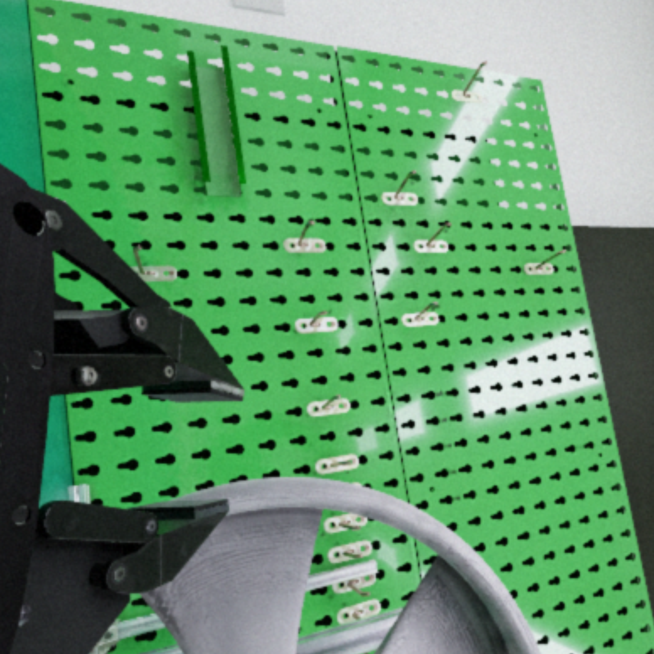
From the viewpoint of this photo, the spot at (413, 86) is 1.04 metres away.
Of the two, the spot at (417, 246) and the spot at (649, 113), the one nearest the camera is the spot at (417, 246).
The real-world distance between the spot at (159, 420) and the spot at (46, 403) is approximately 0.72 metres.
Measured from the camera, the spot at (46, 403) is 0.08 metres away.
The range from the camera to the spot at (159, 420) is 0.75 metres.
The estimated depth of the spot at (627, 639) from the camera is 0.70 metres.
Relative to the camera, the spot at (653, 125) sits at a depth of 1.42 metres.
